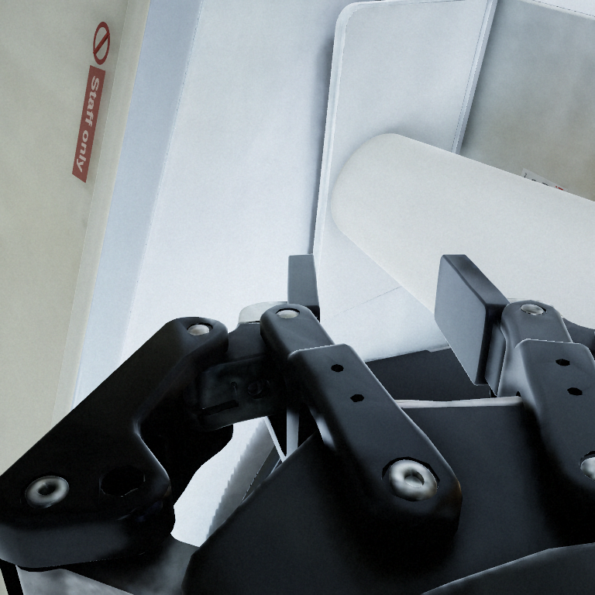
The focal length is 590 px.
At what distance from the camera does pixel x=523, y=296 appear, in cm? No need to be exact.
22cm
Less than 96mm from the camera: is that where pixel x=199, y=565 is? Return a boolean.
true
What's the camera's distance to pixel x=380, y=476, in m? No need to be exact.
0.07m
